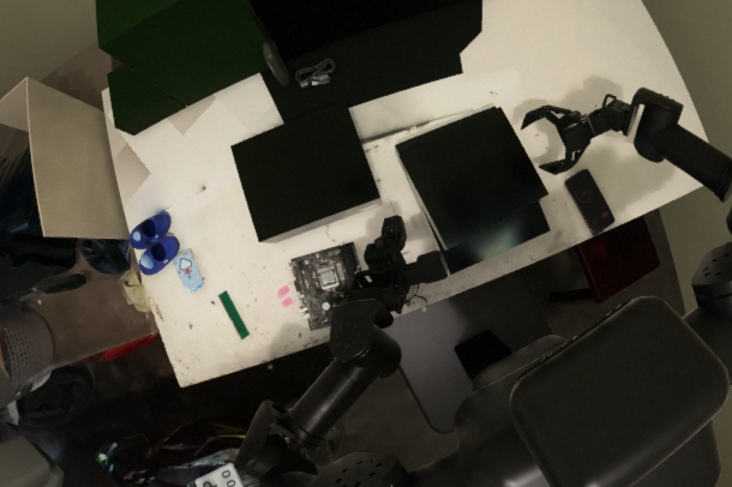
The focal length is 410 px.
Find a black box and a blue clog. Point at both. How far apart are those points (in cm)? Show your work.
Black box: at (315, 167), depth ≈ 90.4 cm
Blue clog: at (154, 228), depth ≈ 104.7 cm
Gap across the image ≈ 50.4 cm
Depth gap = 104.7 - 90.4 = 14.3 cm
Straight-line distance = sqrt(gap across the image^2 + depth gap^2) = sqrt(50.4^2 + 14.3^2) = 52.4 cm
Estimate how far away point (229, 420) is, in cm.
128.6
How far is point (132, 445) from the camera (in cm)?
130.5
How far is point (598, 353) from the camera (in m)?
0.246
